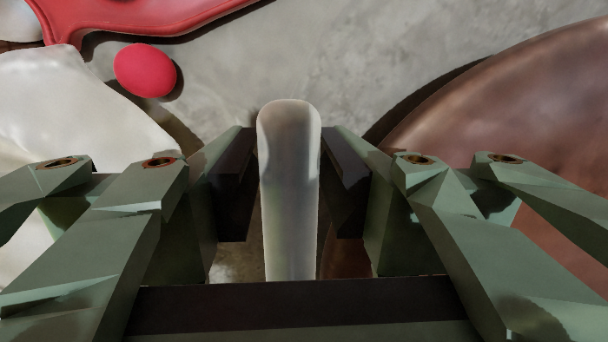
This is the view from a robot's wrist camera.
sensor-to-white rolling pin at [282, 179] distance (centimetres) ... 8.6
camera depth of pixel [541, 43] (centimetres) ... 8.8
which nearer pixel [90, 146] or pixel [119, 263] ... pixel [119, 263]
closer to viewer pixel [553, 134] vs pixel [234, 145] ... pixel [234, 145]
